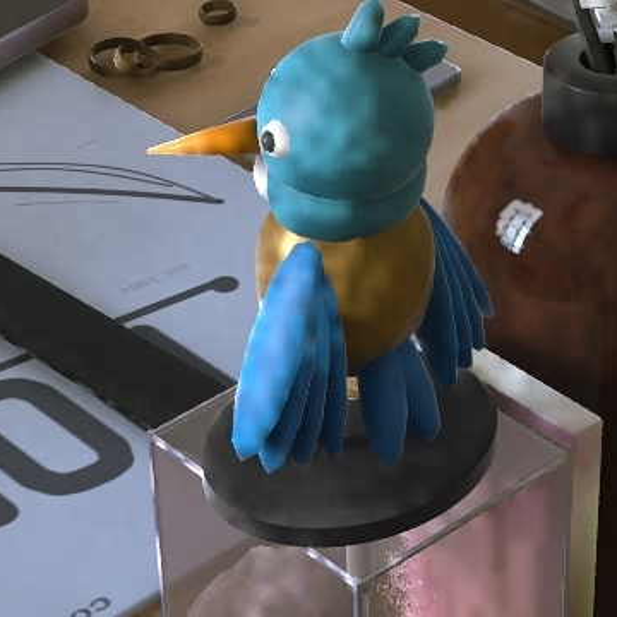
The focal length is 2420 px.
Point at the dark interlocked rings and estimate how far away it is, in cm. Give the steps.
Location: (146, 59)
Opposite edges: (87, 62), (203, 51)
Span in pixels = √((203 − 87)² + (62 − 51)²) = 117 px
True span ≈ 4.1 cm
Depth = focal length × true span / span in pixels = 2420 × 4.1 / 117 = 84.8 cm
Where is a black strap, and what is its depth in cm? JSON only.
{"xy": [67, 350], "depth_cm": 70.3}
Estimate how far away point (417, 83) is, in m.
0.447
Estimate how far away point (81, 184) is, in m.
0.783
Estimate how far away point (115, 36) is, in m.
0.868
